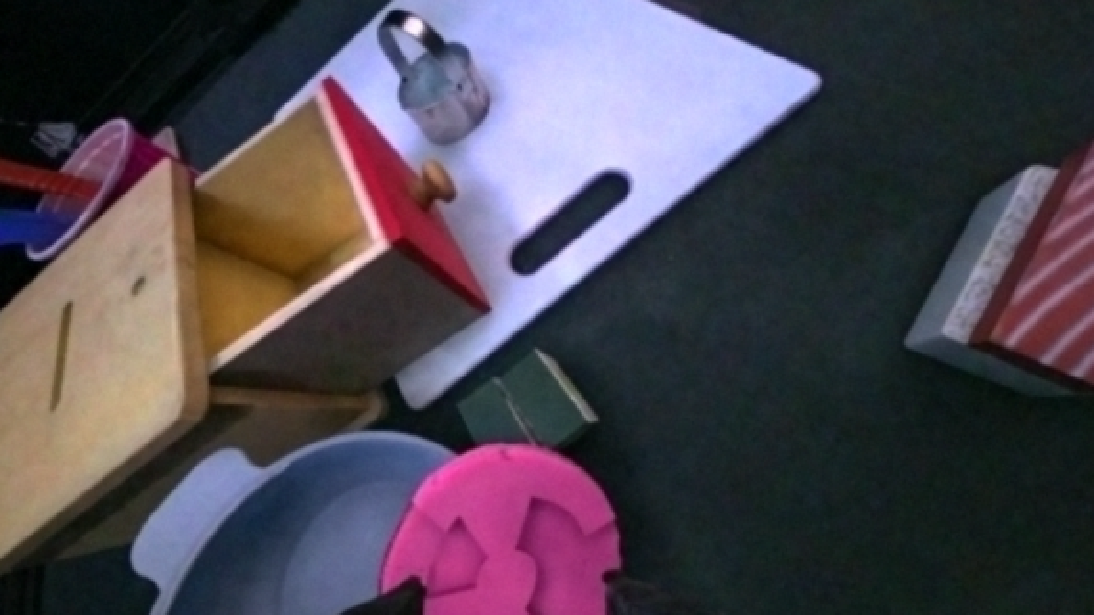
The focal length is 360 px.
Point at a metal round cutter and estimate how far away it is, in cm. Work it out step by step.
Pixel: (456, 106)
Endpoints: (397, 89), (468, 53)
Size in pixels = √((468 - 397)² + (89 - 53)²) = 80 px
Real size ≈ 5.6 cm
Depth = focal length · real size / size in pixels = 360 · 5.6 / 80 = 25.2 cm
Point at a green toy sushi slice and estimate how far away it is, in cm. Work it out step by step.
Pixel: (539, 407)
Endpoints: (518, 362), (576, 438)
Size in pixels = √((576 - 518)² + (438 - 362)²) = 96 px
Real size ≈ 3.8 cm
Depth = focal length · real size / size in pixels = 360 · 3.8 / 96 = 14.2 cm
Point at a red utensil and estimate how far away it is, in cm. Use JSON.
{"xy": [69, 186], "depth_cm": 23.4}
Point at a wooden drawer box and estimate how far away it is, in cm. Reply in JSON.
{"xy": [282, 280], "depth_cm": 25.3}
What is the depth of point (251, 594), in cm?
14.6
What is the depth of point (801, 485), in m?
0.135
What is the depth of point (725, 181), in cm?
18.2
